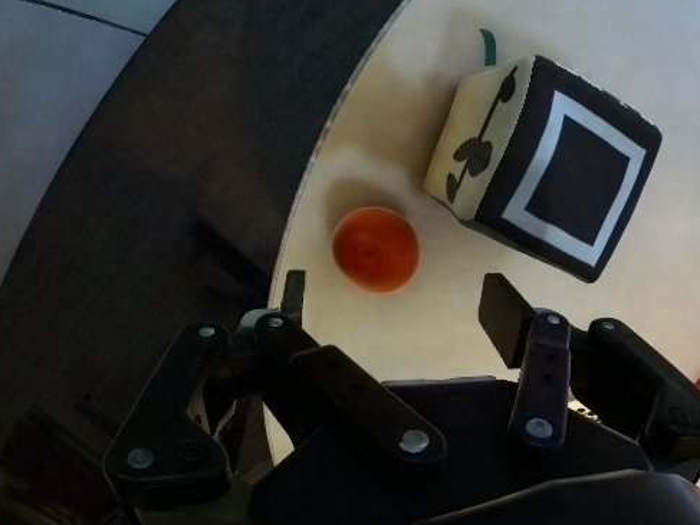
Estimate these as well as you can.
* **tip-to-red orange fruit near (x=378, y=253) offset:** 0.3 centimetres to the left, 0.5 centimetres up and 2.8 centimetres forward
* **jaw alignment to the spot at pixel (x=551, y=295):** 12.4 centimetres to the right and 4.7 centimetres down
* **distance, fingertips to the spot at pixel (x=518, y=269):** 12.7 centimetres
* **jaw tips to the spot at pixel (x=551, y=295) forward along the gripper's pointing direction:** 7.9 centimetres
